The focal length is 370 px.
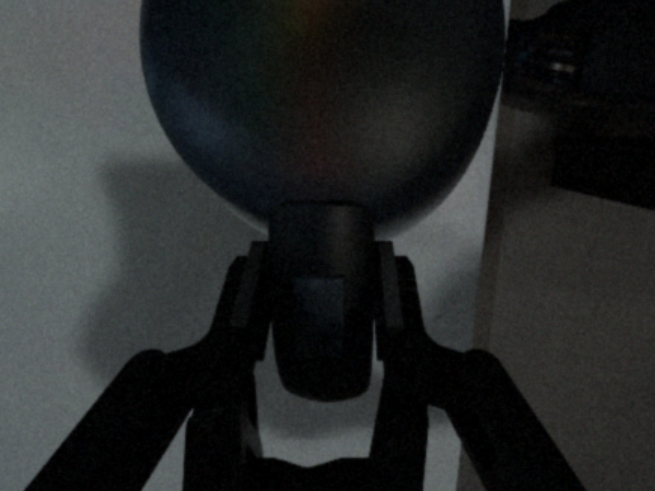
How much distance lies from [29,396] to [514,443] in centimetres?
47.5

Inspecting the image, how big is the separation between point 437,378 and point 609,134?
4.052ft

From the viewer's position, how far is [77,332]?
0.376 m

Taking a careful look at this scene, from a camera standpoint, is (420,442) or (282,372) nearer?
(420,442)

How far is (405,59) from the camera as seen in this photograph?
10.3 cm

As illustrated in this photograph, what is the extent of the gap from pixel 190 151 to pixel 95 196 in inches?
10.55

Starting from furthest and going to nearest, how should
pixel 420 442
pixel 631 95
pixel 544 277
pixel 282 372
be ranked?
1. pixel 544 277
2. pixel 631 95
3. pixel 282 372
4. pixel 420 442

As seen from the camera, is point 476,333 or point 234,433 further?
point 476,333

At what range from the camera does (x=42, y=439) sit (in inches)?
16.26

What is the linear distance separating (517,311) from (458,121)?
1224 millimetres

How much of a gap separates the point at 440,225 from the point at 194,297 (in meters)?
0.238

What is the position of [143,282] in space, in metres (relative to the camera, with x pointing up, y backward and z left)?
(-0.033, -0.359, 0.169)

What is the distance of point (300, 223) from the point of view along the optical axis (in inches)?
4.72

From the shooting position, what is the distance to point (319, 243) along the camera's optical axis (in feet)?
0.395

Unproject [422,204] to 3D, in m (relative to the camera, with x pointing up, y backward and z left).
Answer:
(0.015, -0.136, -0.035)

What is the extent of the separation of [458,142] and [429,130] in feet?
0.037

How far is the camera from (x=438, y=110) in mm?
108

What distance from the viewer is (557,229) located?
108.7cm

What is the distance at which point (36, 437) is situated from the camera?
1.354ft

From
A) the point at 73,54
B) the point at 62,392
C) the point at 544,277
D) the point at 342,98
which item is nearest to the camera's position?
the point at 342,98

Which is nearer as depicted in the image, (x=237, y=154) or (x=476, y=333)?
(x=237, y=154)

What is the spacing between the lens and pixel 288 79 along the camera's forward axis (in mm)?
105

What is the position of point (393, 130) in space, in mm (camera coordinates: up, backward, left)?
(34, -108, -20)
